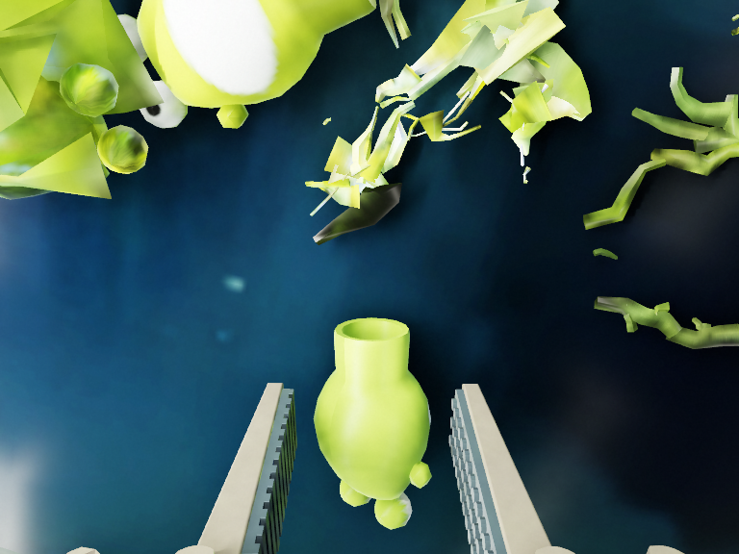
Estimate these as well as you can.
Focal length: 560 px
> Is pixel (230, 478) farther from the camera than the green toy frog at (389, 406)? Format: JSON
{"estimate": false}
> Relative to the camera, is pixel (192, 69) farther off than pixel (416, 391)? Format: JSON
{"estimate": false}
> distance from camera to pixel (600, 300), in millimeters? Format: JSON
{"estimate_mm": 157}
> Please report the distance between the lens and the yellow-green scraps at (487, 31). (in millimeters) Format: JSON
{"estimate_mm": 125}
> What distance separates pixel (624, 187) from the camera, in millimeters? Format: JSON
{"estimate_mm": 142}
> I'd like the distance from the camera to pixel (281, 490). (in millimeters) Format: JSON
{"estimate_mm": 130}
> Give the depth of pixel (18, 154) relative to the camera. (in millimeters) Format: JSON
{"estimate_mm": 113}
